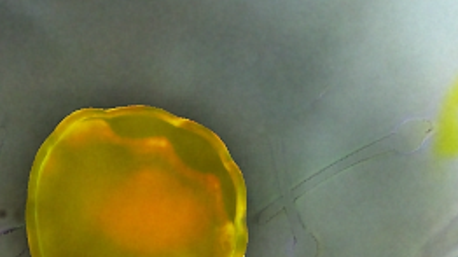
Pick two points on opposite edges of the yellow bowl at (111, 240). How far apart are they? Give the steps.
Real span ~ 5.8 cm
Edge pixels: (26, 215), (246, 206)
Span in the image = sqrt((246 - 26)**2 + (215 - 206)**2) = 220 px
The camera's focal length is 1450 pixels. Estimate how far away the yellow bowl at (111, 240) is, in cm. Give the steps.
Distance from the camera = focal length * real span / span in the image = 1450 * 5.8 / 220 = 38.2 cm
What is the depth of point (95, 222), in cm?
39.7
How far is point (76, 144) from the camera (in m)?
0.393
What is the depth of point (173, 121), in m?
0.393
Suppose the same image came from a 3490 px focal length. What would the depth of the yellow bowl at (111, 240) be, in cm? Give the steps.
Distance from the camera = focal length * real span / span in the image = 3490 * 5.8 / 220 = 92.0 cm
